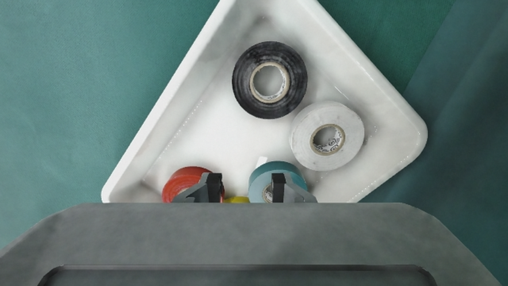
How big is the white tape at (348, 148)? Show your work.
Physical size ≈ 7.8 cm
Edge pixels: (288, 135), (364, 135)
Size in the image = 364 - 288 = 76 px
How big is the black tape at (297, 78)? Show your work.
Physical size ≈ 7.0 cm
Edge pixels: (269, 41), (269, 118)
Size in the image = 118 - 41 = 77 px
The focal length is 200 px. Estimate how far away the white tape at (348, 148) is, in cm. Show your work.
Depth = focal length · physical size / size in the image = 200 · 7.8 / 76 = 20.5 cm
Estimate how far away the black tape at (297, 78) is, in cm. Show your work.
Depth = focal length · physical size / size in the image = 200 · 7.0 / 77 = 18.2 cm
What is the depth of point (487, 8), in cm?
15.9
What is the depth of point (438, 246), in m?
0.086
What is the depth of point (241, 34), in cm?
18.3
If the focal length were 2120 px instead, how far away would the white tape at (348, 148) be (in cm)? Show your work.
Depth = focal length · physical size / size in the image = 2120 · 7.8 / 76 = 217.6 cm
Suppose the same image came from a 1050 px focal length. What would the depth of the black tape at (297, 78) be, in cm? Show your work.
Depth = focal length · physical size / size in the image = 1050 · 7.0 / 77 = 95.5 cm
